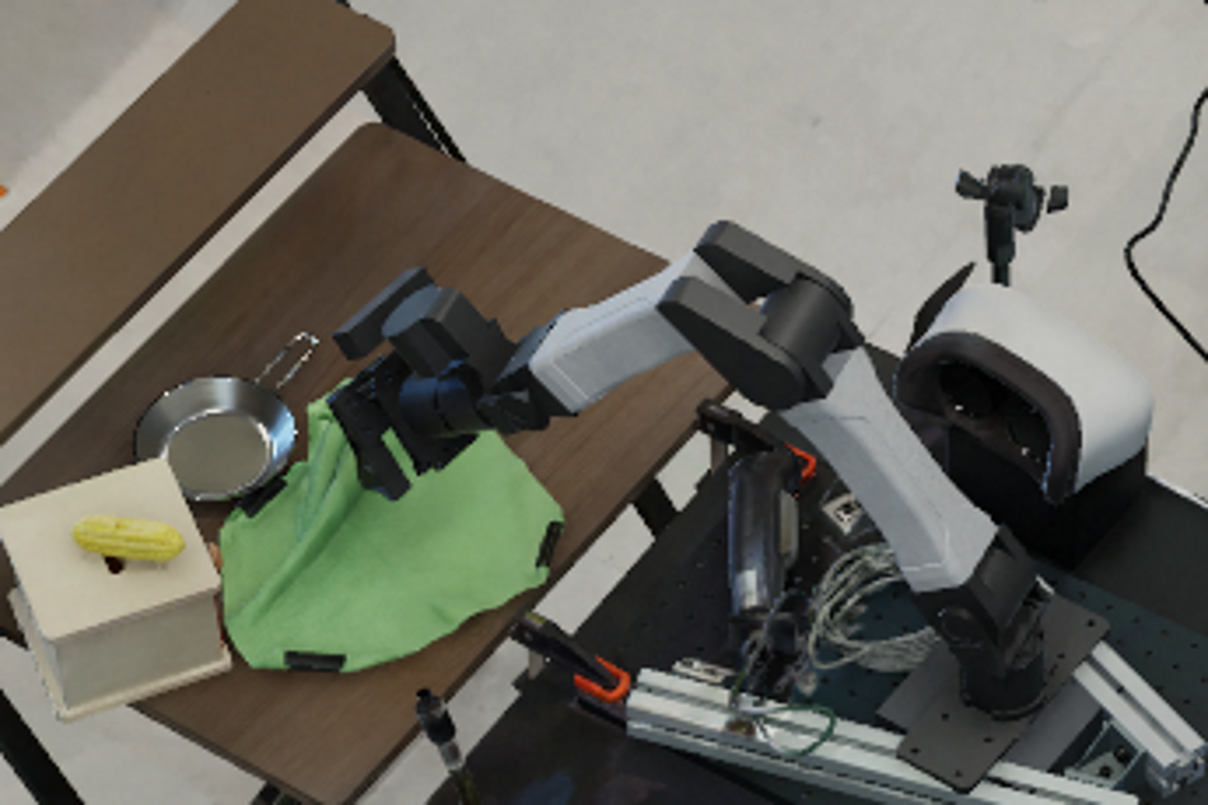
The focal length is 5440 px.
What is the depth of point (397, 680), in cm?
440.3
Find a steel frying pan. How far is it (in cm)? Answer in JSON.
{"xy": [232, 432], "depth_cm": 458.7}
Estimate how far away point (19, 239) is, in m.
4.579
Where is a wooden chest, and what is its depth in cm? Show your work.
Pixel: (61, 600)
Endpoints: (84, 483), (153, 692)
Apparent size = √((153 - 84)² + (692 - 483)²) = 220 px
True size ≈ 17.9 cm
Depth = focal length · true size / apparent size = 5440 · 17.9 / 220 = 442.6 cm
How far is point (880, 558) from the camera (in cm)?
432.0
